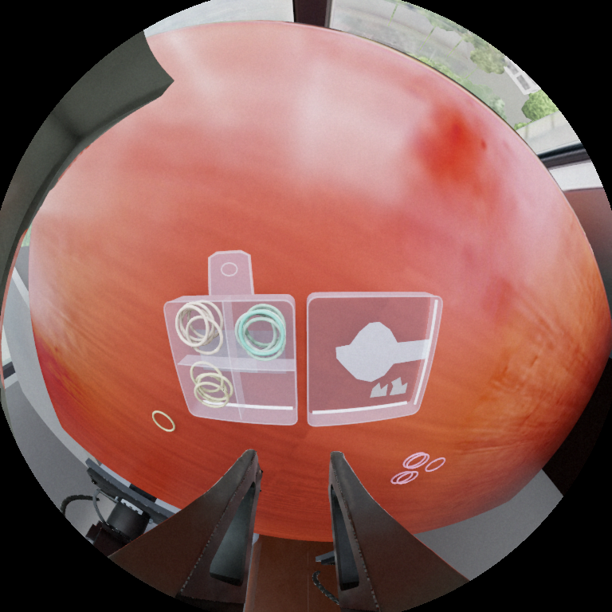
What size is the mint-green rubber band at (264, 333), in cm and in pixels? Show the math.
True span ≈ 2.0 cm
Edge pixels: (239, 333), (285, 333)
Apparent span = 285 - 239 = 46 px
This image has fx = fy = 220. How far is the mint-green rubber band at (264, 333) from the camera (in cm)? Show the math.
Distance from the camera = focal length · true span / apparent span = 220 · 2.0 / 46 = 9.6 cm
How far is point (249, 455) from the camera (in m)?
0.072
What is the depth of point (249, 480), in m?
0.062
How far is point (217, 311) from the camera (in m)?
0.099
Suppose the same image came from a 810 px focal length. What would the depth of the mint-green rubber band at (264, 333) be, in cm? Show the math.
Distance from the camera = focal length · true span / apparent span = 810 · 2.0 / 46 = 35.2 cm
